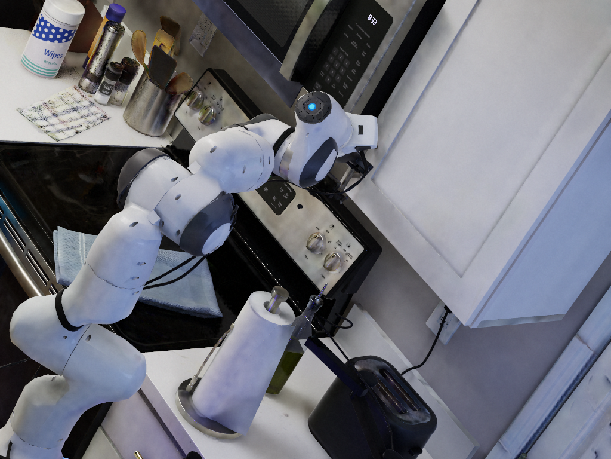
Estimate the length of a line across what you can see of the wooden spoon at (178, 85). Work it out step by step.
Actual size: about 7.5 cm
Opposite edges: (170, 94), (189, 75)
Apparent size = sqrt((189 - 170)^2 + (94 - 75)^2) = 27 px
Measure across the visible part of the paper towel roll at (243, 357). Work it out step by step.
Actual size: about 12.5 cm
Opposite edges: (220, 346), (274, 373)
Apparent size = sqrt((274 - 220)^2 + (373 - 346)^2) = 60 px
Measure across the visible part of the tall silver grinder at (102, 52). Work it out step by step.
Actual size: about 21.6 cm
Opposite edges: (85, 91), (117, 22)
Apparent size = sqrt((117 - 85)^2 + (91 - 22)^2) = 76 px
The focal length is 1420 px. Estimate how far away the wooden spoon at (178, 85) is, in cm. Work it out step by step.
Distance = focal length * actual size / apparent size = 1420 * 7.5 / 27 = 394.4 cm
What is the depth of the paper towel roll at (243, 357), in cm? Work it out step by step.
Distance = focal length * actual size / apparent size = 1420 * 12.5 / 60 = 295.8 cm
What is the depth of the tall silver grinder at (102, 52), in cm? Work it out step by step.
Distance = focal length * actual size / apparent size = 1420 * 21.6 / 76 = 403.6 cm
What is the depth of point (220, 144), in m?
2.40
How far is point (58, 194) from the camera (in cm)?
344.2
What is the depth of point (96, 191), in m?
3.53
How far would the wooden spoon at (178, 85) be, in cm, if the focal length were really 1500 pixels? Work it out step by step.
Distance = focal length * actual size / apparent size = 1500 * 7.5 / 27 = 416.7 cm
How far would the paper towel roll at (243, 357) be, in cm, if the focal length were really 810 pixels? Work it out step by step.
Distance = focal length * actual size / apparent size = 810 * 12.5 / 60 = 168.8 cm
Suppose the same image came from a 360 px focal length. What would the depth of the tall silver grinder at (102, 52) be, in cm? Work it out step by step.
Distance = focal length * actual size / apparent size = 360 * 21.6 / 76 = 102.3 cm
